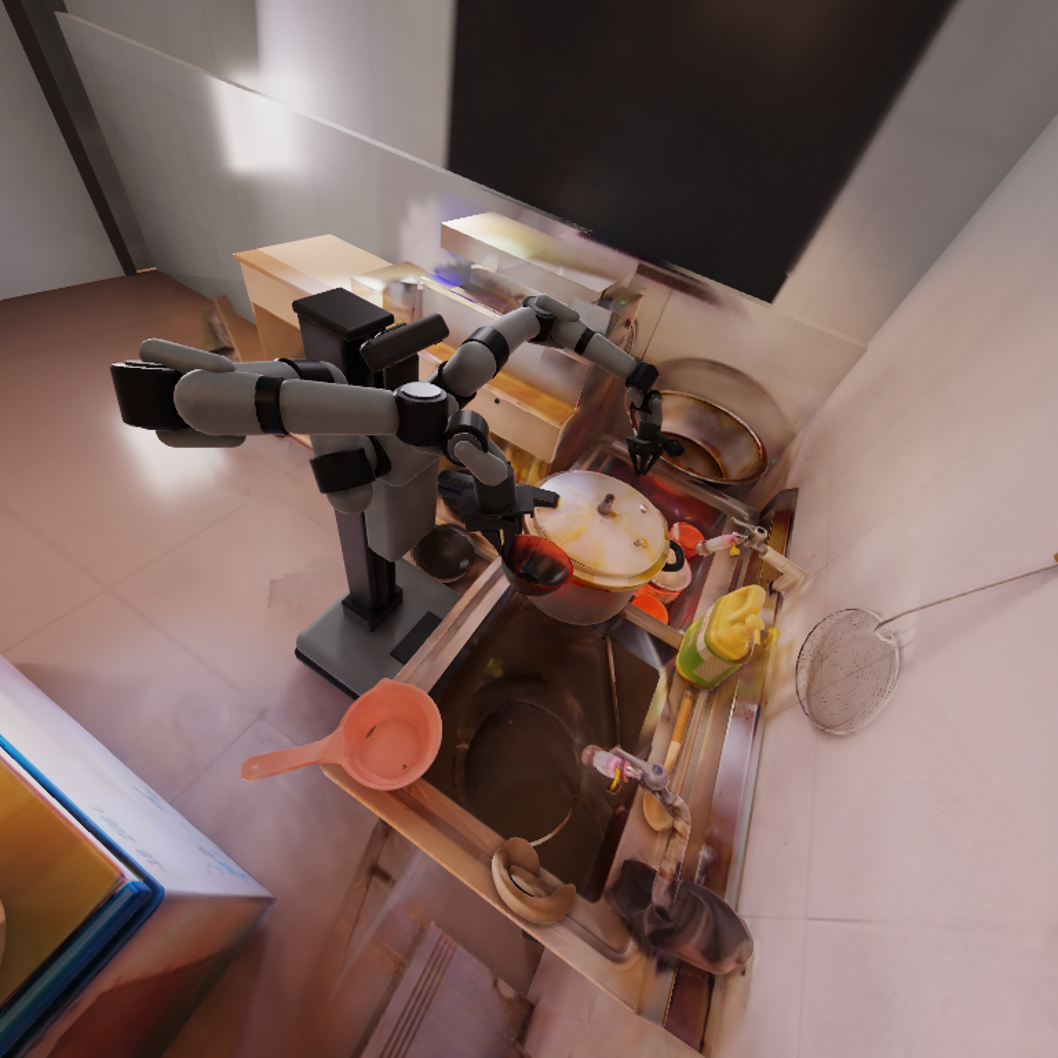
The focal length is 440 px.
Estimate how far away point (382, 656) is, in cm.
140.9
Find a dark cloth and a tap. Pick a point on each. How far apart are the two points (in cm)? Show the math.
Dark cloth: at (717, 926), depth ~ 53.1 cm
Tap: at (777, 558), depth ~ 93.9 cm
Difference across the image ~ 52.1 cm
Depth difference = 93.9 - 53.1 = 40.8 cm
Straight-line distance = sqrt(difference across the image**2 + depth difference**2) = sqrt(52.1**2 + 40.8**2) = 66.2 cm
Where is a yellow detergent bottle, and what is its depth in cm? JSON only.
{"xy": [733, 608], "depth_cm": 86.0}
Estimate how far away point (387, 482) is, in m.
0.822
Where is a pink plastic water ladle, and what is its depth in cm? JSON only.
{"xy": [400, 714], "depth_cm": 76.1}
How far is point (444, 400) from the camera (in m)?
0.510
